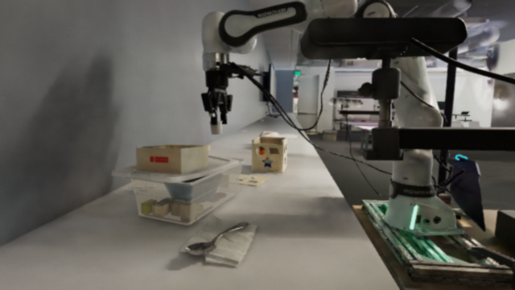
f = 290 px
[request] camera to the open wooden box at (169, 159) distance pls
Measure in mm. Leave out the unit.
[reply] 685
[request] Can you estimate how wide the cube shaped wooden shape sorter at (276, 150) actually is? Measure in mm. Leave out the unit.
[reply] 166
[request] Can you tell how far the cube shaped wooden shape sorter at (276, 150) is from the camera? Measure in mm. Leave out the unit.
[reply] 1373
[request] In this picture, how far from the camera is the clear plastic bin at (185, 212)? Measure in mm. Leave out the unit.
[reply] 685
